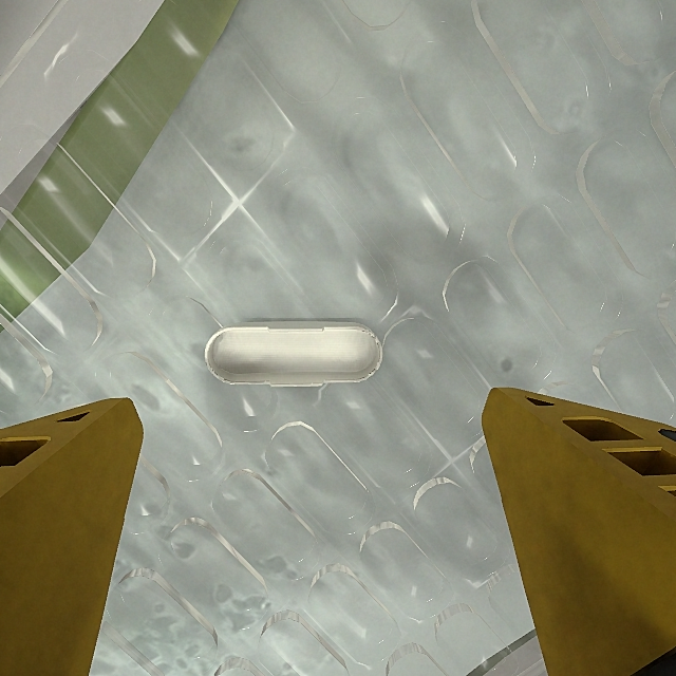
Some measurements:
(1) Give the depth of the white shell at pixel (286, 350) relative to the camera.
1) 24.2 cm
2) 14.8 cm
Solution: 2)
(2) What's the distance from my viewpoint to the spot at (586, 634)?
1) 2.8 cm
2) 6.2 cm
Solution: 2)
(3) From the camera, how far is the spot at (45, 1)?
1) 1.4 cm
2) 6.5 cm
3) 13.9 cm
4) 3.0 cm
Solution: 3)
